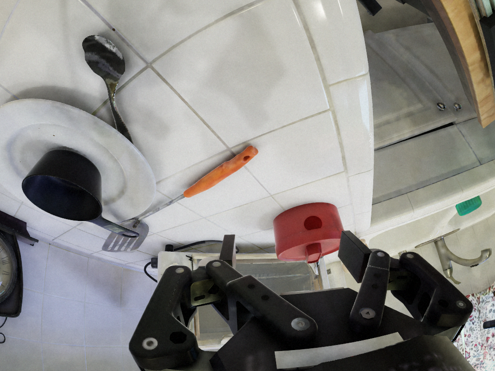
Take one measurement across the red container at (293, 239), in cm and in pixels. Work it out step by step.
Physical size ≈ 11.0 cm
Opposite edges: (274, 239), (343, 227)
Apparent size = √((343 - 274)² + (239 - 227)²) = 70 px
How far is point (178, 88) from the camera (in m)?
0.153
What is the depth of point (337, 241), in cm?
34.1
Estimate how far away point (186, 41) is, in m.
0.121
